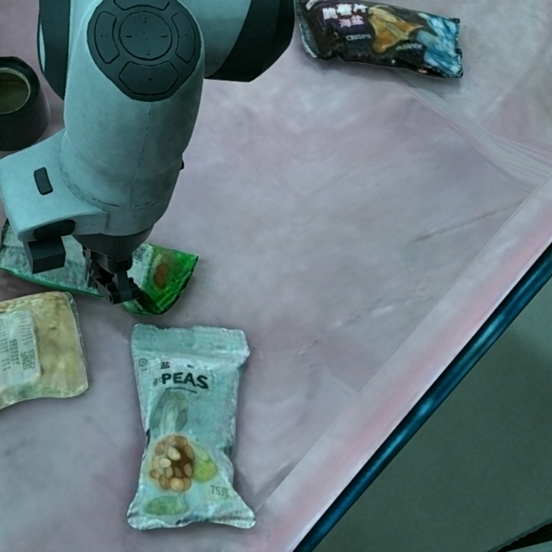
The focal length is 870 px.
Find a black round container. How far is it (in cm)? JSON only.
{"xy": [21, 99], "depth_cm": 100.2}
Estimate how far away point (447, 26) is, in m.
1.063
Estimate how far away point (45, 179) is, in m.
0.627
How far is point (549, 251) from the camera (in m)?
0.976
